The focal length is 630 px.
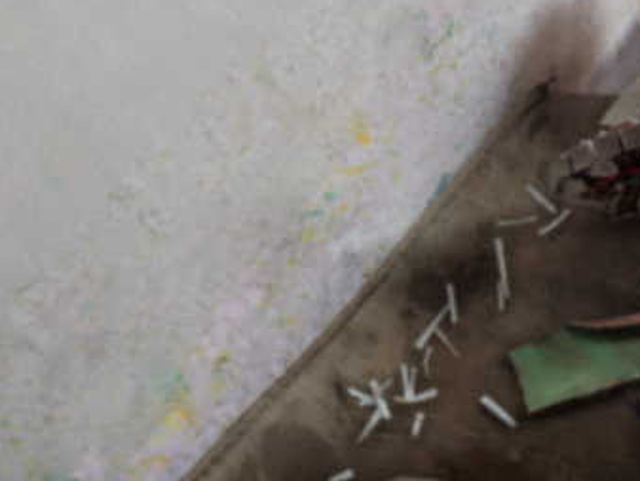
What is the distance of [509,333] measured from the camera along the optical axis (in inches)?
14.28

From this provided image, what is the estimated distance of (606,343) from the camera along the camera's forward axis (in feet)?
1.05

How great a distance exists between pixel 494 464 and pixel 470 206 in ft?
0.61

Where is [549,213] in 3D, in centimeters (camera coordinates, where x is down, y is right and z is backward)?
(-1.7, 15.5, -40.3)

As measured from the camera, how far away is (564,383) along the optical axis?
0.32 metres

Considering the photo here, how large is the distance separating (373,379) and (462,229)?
0.398 ft

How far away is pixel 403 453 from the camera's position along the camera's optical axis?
348mm

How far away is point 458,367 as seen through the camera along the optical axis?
1.201 ft

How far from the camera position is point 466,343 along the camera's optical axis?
1.228 feet

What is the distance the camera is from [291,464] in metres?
0.38

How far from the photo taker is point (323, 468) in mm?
367

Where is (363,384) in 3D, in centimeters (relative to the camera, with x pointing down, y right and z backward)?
(9.1, 2.6, -38.9)
